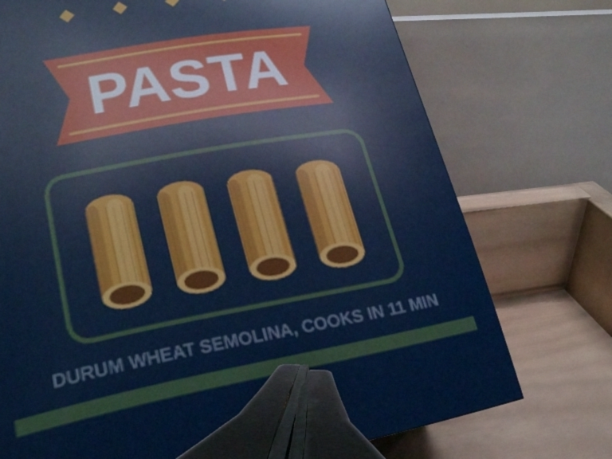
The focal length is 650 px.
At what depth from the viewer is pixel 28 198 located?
0.587 feet

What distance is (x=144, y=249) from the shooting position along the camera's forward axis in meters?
0.178

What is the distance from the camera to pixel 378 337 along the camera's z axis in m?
0.182

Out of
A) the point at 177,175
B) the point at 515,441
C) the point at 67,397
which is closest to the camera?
the point at 67,397

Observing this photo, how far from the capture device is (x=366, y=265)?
188 millimetres

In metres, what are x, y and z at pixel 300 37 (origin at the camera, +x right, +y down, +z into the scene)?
(-0.002, -0.062, 0.208)

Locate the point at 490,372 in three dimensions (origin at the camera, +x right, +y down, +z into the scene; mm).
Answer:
(53, 41, 185)

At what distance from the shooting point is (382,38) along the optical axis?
0.215 metres

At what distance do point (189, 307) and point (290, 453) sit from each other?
91 millimetres

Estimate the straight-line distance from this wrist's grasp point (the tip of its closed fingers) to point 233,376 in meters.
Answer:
0.037

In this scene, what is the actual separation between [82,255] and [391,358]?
90 millimetres

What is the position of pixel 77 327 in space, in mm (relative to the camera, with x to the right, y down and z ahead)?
(-60, 26, 169)

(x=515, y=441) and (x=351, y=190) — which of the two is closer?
(x=351, y=190)

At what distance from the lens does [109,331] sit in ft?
0.557

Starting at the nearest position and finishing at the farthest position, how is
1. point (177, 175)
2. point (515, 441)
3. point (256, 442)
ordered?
point (256, 442), point (177, 175), point (515, 441)

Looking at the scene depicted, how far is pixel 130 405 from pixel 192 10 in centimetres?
12.0

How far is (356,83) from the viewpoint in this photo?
8.15 inches

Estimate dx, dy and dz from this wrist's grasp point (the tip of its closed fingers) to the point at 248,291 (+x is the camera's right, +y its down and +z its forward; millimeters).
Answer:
(-14, -12, 38)

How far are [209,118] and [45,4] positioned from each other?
63 mm

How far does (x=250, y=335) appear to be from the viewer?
17.6 cm

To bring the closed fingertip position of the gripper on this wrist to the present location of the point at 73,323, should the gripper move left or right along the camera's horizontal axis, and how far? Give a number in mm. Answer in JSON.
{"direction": "left", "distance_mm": 59}

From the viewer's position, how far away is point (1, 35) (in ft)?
0.634

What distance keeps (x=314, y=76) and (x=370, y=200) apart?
0.044 metres

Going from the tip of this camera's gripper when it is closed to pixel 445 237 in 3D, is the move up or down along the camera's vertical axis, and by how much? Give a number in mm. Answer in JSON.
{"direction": "up", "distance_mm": 26}

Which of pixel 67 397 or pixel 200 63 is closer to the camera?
pixel 67 397

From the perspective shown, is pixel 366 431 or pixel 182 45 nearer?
pixel 366 431
